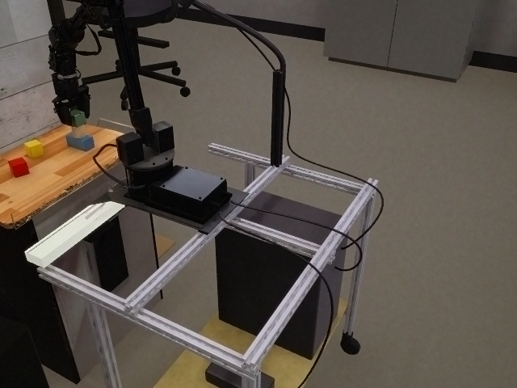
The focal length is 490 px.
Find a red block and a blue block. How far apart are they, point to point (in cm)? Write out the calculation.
Red block: pixel (20, 163), depth ~ 104.6 cm
Blue block: pixel (83, 146), depth ~ 114.8 cm
Gap in the image plane ~ 10.8 cm
Depth gap = 114.8 - 104.6 = 10.2 cm
Total distance = sqrt(gap in the image plane**2 + depth gap**2) = sqrt(10.8**2 + 10.2**2) = 14.9 cm
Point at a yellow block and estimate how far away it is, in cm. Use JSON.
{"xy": [35, 152], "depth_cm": 112.2}
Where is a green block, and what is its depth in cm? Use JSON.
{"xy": [77, 122], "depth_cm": 112.5}
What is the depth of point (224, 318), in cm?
118.8
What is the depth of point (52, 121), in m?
1.239
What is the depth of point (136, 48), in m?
2.789
